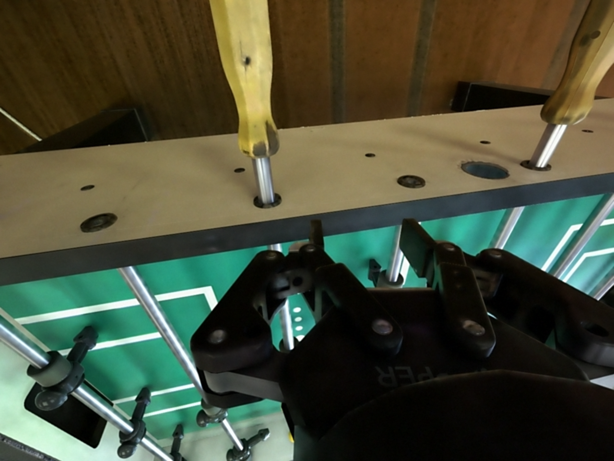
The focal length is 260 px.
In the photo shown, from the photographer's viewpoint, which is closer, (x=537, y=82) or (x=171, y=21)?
(x=171, y=21)

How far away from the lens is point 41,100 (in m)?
0.809

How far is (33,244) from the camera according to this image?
0.673ft

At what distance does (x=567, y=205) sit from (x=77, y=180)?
2.441 ft

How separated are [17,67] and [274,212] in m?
1.087

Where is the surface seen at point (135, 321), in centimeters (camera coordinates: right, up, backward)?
(-27.3, -14.5, -40.8)

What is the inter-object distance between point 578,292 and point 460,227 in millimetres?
372

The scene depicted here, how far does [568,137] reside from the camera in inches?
14.10

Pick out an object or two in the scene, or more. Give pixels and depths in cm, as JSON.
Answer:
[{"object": "foosball stick", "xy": [250, 33], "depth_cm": 15.7}]

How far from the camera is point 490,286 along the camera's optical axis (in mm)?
118

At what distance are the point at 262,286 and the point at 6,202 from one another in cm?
34.3

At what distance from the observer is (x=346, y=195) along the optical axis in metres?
0.248

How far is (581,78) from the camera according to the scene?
0.226m

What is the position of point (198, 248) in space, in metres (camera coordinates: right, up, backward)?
(-0.094, -0.015, -0.220)

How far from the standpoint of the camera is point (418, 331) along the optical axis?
80 mm

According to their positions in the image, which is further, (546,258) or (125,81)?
(125,81)

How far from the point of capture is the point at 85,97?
82.6cm
